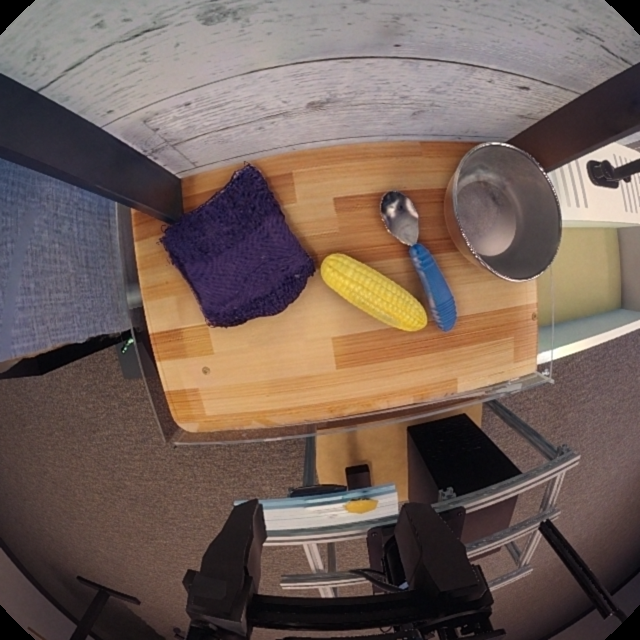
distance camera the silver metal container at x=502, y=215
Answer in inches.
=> 9.2 inches
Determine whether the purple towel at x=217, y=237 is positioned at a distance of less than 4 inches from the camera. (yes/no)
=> no
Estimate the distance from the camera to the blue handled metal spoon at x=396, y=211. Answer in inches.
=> 9.2 inches
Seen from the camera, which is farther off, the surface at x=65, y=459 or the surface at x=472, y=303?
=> the surface at x=65, y=459
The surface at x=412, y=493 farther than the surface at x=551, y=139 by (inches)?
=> 18.3 inches
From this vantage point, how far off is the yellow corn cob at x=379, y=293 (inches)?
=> 8.4 inches
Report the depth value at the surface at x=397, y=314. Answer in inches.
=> 8.5 inches
